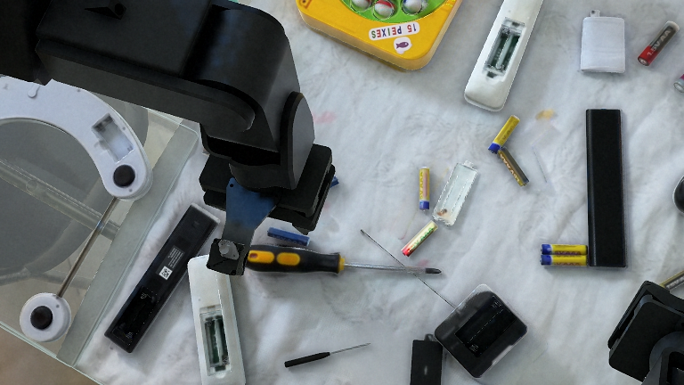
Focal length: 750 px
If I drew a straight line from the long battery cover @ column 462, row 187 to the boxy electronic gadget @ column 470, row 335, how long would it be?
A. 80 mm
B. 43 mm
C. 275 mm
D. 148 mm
D.
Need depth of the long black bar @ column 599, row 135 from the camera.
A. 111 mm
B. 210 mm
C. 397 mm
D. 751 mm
D.
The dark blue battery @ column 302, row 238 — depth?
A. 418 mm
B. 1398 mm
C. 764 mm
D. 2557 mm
C.
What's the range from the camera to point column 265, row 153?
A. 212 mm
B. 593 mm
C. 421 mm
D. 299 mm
B.
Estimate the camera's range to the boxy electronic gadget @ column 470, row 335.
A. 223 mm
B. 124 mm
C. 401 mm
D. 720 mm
D.
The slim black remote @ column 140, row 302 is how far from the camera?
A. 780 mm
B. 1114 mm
A.
